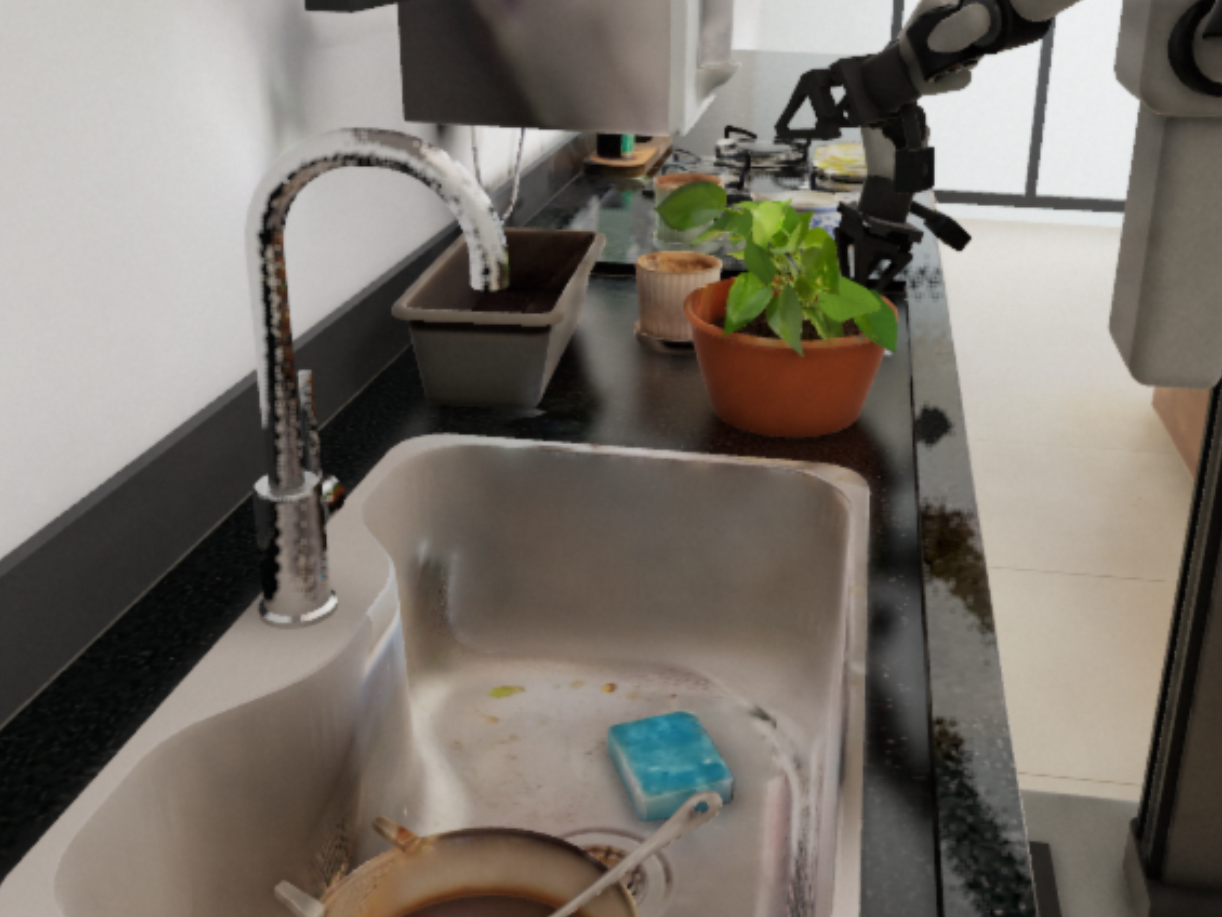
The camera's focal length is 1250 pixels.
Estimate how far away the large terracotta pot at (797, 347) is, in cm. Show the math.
True size ≈ 23.6 cm
Edges: (757, 201), (826, 434)
Apparent size = √((826 − 757)² + (434 − 201)²) = 243 px
Distance from the camera = focal length × true size ÷ apparent size = 1250 × 23.6 ÷ 243 = 121.4 cm
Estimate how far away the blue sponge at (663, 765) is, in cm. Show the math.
True size ≈ 8.6 cm
Edges: (619, 776), (720, 752)
Apparent size = √((720 − 619)² + (776 − 752)²) = 104 px
Distance from the camera = focal length × true size ÷ apparent size = 1250 × 8.6 ÷ 104 = 103.4 cm
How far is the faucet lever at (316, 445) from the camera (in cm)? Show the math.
True size ≈ 10.3 cm
Edges: (298, 378), (335, 515)
Apparent size = √((335 − 298)² + (515 − 378)²) = 142 px
Distance from the camera = focal length × true size ÷ apparent size = 1250 × 10.3 ÷ 142 = 90.7 cm
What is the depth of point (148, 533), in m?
0.918
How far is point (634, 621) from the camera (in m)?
1.214
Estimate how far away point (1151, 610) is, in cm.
264.8
